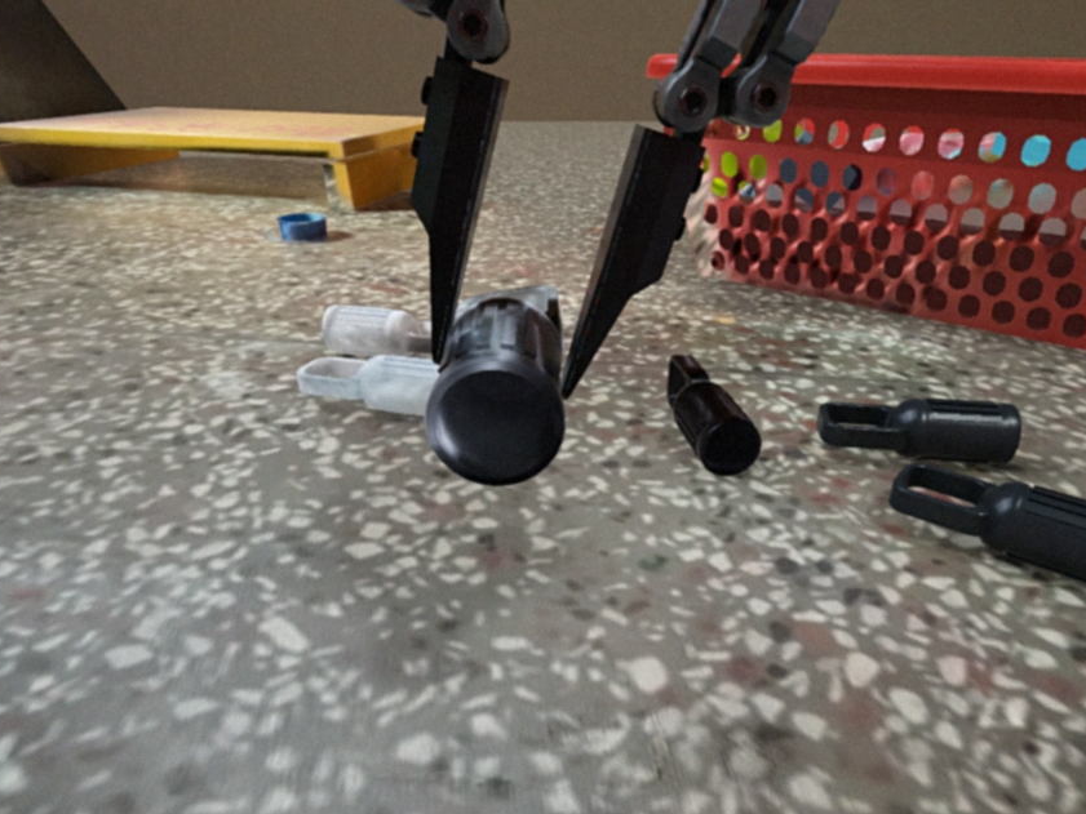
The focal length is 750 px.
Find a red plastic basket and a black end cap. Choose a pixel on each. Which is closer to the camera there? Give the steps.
Red plastic basket: at (951, 90), depth ≈ 42.8 cm
Black end cap: at (1081, 534), depth ≈ 25.6 cm
Depths: 25.6 < 42.8
Answer: black end cap
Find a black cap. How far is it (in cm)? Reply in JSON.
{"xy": [515, 409], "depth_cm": 18.1}
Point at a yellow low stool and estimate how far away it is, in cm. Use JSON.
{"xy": [102, 136], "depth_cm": 83.5}
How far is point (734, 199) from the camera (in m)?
0.549
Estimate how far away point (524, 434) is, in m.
0.167
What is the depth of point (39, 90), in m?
1.119
